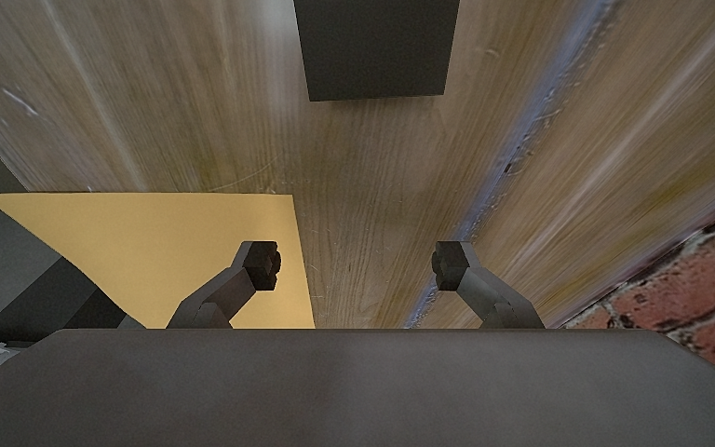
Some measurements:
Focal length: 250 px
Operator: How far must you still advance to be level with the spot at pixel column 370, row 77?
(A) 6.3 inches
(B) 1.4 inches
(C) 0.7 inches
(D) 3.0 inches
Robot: (D) 3.0 inches
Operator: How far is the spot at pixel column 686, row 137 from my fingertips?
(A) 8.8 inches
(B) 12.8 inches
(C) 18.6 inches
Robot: (B) 12.8 inches
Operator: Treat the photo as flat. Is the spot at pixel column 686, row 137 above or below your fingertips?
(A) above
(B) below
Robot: (A) above
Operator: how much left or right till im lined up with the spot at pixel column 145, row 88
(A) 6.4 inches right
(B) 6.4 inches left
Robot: (B) 6.4 inches left
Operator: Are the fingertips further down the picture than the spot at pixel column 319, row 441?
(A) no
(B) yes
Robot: (A) no
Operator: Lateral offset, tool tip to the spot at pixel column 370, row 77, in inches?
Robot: 0.3 inches right
